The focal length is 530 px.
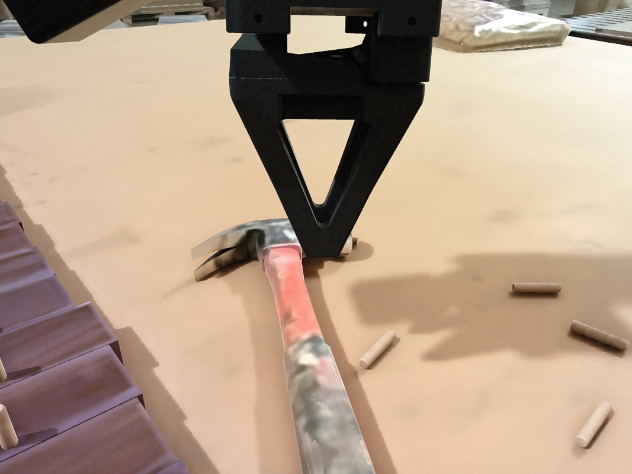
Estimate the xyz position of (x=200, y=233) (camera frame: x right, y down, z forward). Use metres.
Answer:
(-0.086, -0.002, 0.400)

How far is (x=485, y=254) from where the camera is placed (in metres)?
0.379

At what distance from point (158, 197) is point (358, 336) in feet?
0.777

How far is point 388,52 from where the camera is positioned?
171mm

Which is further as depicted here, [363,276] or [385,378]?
[363,276]

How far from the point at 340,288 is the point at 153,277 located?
0.402ft

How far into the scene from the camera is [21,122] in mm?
617

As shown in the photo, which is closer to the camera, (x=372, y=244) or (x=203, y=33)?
(x=372, y=244)

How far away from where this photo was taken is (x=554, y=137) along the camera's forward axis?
0.604 m

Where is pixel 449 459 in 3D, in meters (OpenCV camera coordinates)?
(0.058, 0.097, 0.231)

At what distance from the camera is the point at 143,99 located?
0.705m

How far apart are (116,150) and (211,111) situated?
15.6cm

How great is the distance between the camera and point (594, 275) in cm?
35.8

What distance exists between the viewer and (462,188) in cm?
47.7

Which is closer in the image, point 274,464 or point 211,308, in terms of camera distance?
point 274,464

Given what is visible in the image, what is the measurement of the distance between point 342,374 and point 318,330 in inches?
1.01

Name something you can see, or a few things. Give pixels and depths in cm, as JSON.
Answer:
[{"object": "wooden peg", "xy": [592, 331], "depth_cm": 29.8}]

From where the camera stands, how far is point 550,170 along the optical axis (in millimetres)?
516
